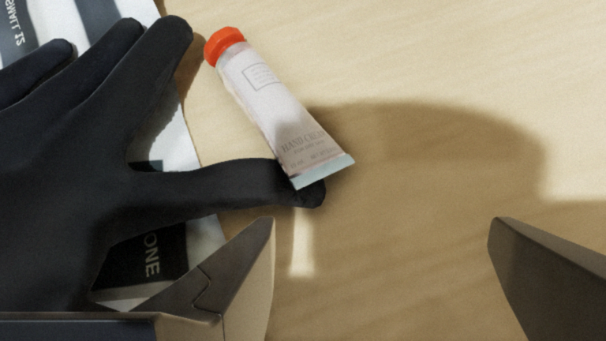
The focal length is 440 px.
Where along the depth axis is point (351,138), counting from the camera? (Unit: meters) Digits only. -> 0.189
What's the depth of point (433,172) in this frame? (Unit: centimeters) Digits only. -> 18.3
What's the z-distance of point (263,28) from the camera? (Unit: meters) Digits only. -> 0.210
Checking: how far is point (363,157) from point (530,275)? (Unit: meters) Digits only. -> 0.095
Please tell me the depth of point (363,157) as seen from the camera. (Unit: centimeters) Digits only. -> 18.5
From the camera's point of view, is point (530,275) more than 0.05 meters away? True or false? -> True.
